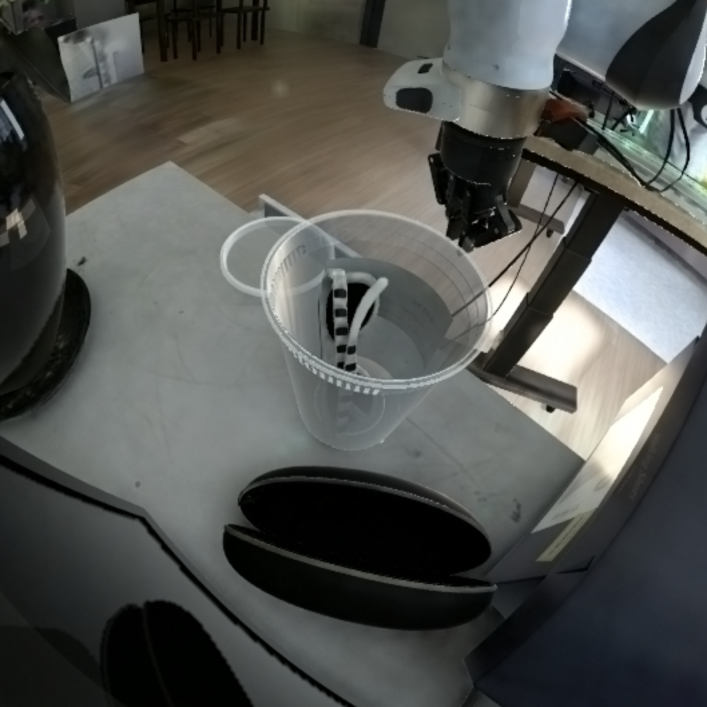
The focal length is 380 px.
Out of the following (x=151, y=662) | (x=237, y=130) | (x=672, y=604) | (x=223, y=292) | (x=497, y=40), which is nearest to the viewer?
(x=151, y=662)

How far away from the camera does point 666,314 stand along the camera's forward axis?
1.369 m

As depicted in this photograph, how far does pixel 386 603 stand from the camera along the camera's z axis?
15.2 centimetres

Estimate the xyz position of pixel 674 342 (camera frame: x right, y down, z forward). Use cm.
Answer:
(146.3, -2.7, 127.2)

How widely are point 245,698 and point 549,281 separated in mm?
772

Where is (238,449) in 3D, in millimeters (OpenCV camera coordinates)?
(-84, 71, 261)

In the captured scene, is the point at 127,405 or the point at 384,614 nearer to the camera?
the point at 384,614

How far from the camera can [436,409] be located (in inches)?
11.79

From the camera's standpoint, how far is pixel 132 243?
0.359m

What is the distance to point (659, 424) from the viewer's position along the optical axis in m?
0.160

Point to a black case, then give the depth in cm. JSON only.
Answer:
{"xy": [341, 531], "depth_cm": 23.7}

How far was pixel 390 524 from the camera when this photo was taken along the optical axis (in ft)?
0.779

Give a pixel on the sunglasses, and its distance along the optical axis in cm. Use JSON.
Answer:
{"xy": [344, 296], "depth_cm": 22.9}

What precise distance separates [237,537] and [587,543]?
17.7 cm

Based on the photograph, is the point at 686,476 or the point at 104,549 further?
the point at 686,476

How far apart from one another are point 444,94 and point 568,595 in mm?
317

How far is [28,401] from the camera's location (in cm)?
24.3

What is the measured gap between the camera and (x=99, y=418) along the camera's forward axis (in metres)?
0.254

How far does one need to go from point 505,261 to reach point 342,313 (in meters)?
1.328

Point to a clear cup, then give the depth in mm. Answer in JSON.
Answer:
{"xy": [452, 296], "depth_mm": 215}
